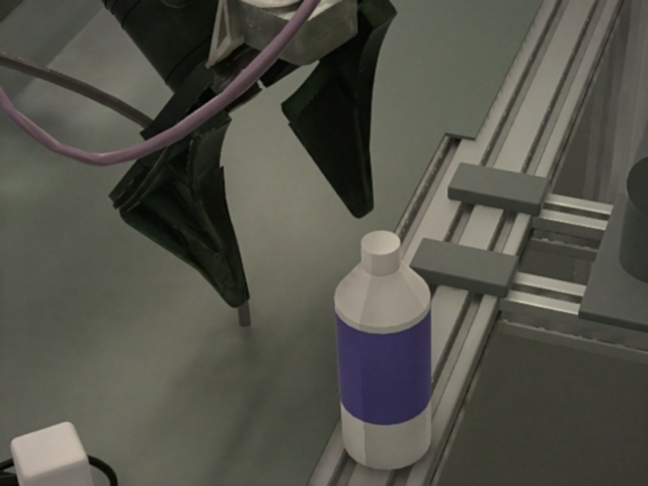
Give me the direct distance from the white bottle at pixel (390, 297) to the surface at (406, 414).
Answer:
7.7 cm
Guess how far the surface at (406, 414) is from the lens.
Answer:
75.5 cm
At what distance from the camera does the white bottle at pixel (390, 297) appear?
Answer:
71.4 cm
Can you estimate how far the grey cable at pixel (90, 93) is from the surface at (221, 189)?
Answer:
12.0 cm
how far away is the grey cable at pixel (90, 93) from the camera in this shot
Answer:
76.3 cm
